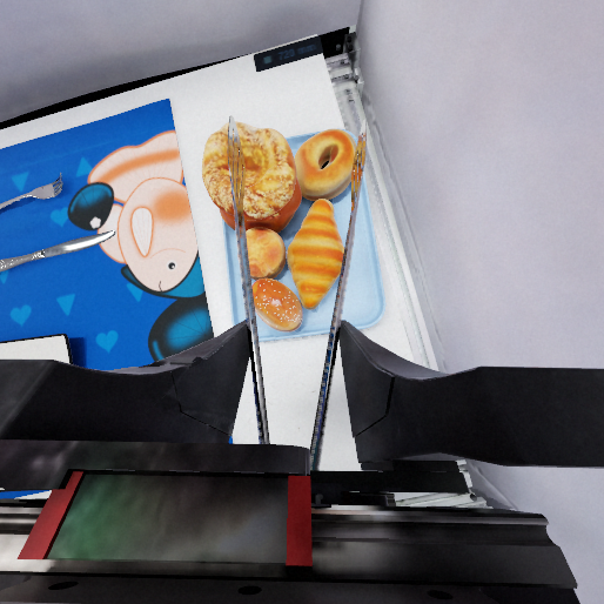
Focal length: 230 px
Query: Please tell me the depth of the oval brown bread @ column 272, row 293 as seen from the camera. In cm, please. Round it. Write numbers in words.
Result: thirty centimetres
Query: Which is the far one, the surface at column 396, row 140 or the yellow orange croissant @ column 308, row 254?
Result: the surface at column 396, row 140
Query: Depth estimate for the silver fork @ column 49, row 193, please. In cm, please. Round it. Write numbers in words.
Result: forty centimetres
Query: Let me know the depth of the blue cartoon placemat @ column 153, row 267. In cm, please. Round it. Write numbers in words.
Result: thirty-six centimetres
